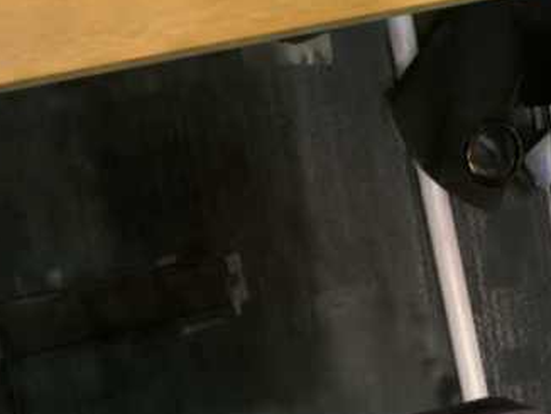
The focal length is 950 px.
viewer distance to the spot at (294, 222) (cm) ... 113.6
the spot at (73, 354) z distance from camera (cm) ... 108.8
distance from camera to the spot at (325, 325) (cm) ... 115.3
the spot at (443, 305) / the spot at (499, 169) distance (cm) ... 18.9
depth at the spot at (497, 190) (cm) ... 111.0
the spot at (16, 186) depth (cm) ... 106.2
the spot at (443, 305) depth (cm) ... 118.5
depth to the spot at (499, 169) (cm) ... 111.0
